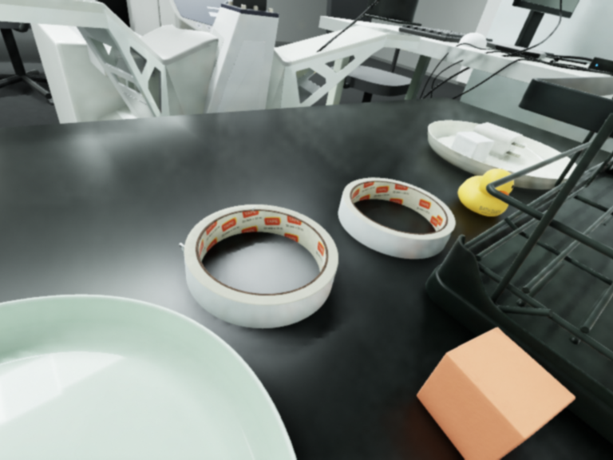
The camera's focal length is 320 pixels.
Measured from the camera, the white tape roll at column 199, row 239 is 19 cm away.
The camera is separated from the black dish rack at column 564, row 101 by 13 cm.
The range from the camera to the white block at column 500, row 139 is 43 cm.
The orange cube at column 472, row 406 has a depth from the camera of 12 cm.
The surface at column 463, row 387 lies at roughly 13 cm from the camera.
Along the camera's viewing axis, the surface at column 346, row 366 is 16 cm out.
